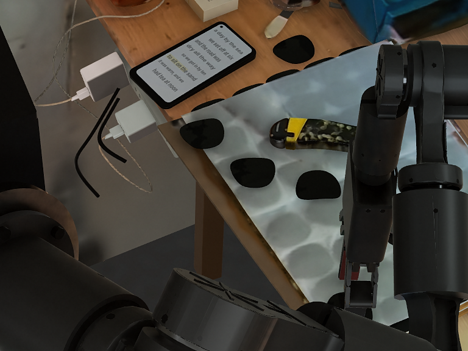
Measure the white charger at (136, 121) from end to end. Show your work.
Real size ≈ 4.8 cm
Endpoints: (128, 106), (144, 136)
Size in pixels = √((144 − 128)² + (136 − 106)²) = 34 px
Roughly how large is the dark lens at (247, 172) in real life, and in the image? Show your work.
Real size ≈ 5.4 cm
Endpoints: (231, 172), (275, 172)
Size in pixels = 275 − 231 = 44 px
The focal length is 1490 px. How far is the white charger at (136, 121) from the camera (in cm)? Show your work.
Distance from the camera = focal length × real size / size in pixels = 1490 × 4.8 / 34 = 210.4 cm
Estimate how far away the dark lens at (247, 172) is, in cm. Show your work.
Distance from the camera = focal length × real size / size in pixels = 1490 × 5.4 / 44 = 182.9 cm
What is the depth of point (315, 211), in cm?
178.7
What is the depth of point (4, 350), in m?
1.151
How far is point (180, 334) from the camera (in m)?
1.042
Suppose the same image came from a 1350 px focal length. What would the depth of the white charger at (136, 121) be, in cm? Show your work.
Distance from the camera = focal length × real size / size in pixels = 1350 × 4.8 / 34 = 190.6 cm
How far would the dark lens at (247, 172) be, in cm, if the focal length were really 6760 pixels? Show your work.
Distance from the camera = focal length × real size / size in pixels = 6760 × 5.4 / 44 = 829.6 cm
